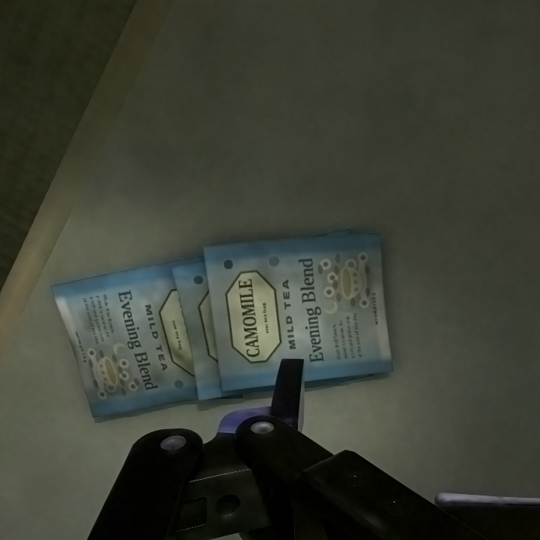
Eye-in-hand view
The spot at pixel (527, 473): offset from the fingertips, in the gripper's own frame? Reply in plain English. You'd move 6.1 cm to the right, 7.9 cm down and 5.6 cm forward.
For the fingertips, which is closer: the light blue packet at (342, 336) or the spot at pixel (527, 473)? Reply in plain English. The light blue packet at (342, 336) is closer.
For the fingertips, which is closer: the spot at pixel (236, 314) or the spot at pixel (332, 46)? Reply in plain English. The spot at pixel (236, 314) is closer.
